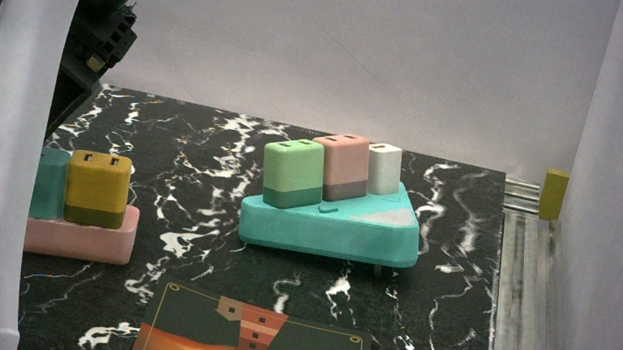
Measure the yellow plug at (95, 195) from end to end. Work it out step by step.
Real size: about 5.0 cm
Endpoints: (91, 225), (101, 153)
Apparent size = sqrt((101 - 91)^2 + (225 - 153)^2) = 73 px
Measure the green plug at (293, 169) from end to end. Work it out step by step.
Real size: about 5.2 cm
Endpoints: (292, 208), (294, 140)
Apparent size = sqrt((294 - 292)^2 + (208 - 140)^2) = 68 px
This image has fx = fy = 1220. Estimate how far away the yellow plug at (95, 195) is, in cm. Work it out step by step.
Depth = focal length * real size / apparent size = 1220 * 5.0 / 73 = 83.6 cm
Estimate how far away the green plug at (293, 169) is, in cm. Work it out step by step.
Depth = focal length * real size / apparent size = 1220 * 5.2 / 68 = 93.3 cm
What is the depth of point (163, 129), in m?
1.10
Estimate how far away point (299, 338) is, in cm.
78.4
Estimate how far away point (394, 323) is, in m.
0.84
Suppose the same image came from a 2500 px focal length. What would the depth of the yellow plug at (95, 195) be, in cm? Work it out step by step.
Depth = focal length * real size / apparent size = 2500 * 5.0 / 73 = 171.2 cm
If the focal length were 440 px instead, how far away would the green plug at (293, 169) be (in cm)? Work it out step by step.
Depth = focal length * real size / apparent size = 440 * 5.2 / 68 = 33.6 cm
